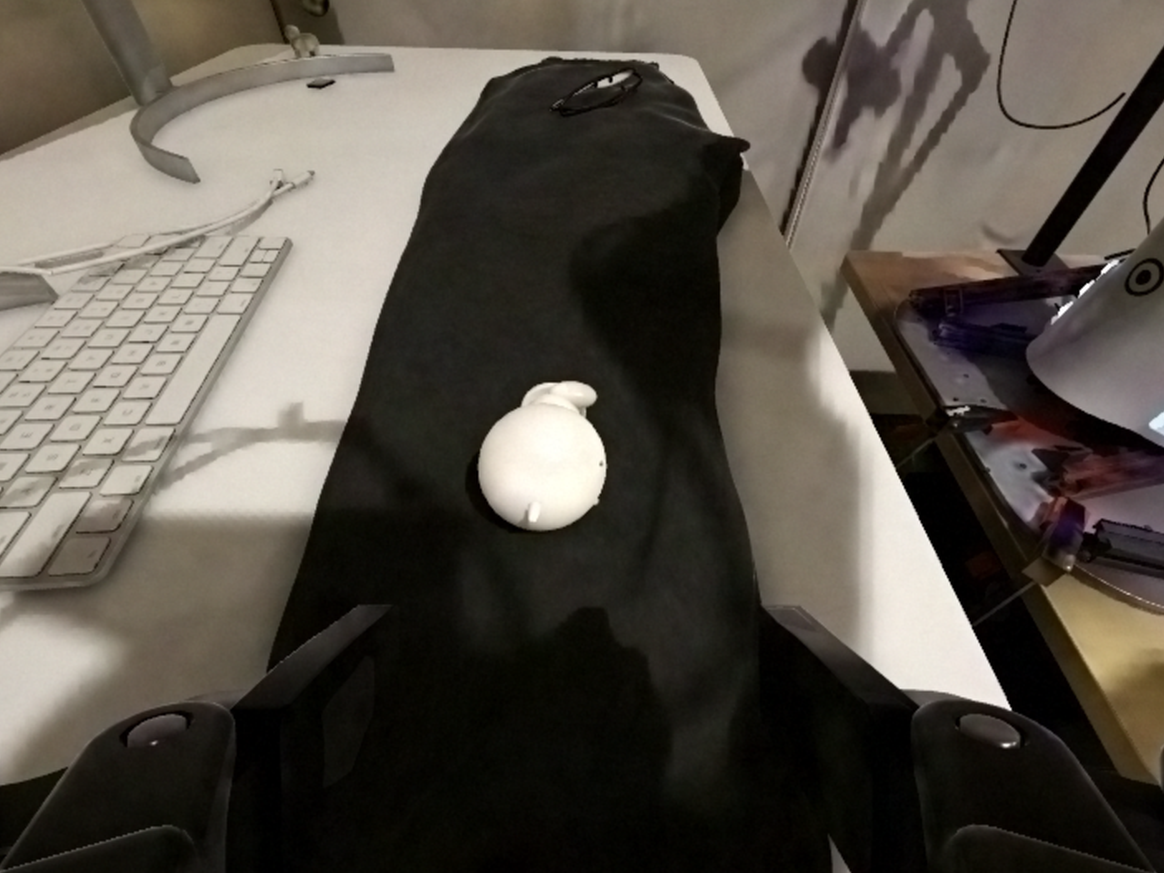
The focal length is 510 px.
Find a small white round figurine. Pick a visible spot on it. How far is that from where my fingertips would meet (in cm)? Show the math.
Where the fingertips would meet: at (578, 648), depth ≈ 10.0 cm
Small white round figurine: at (520, 464), depth ≈ 16.9 cm
Ahead = object depth - fingertip depth = 16.9 - 10.0 = 6.9 cm
Right of the fingertips ≈ -1.9 cm
Down from the fingertips ≈ -3.1 cm
Straight-line distance = √(ahead² + right² + down²) = √(6.9² + (-1.9)² + (-3.1)²) = 7.8 cm
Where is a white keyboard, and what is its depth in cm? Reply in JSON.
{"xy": [141, 358], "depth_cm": 28.2}
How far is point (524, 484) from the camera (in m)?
0.169
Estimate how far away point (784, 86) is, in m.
1.017
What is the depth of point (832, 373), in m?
0.294
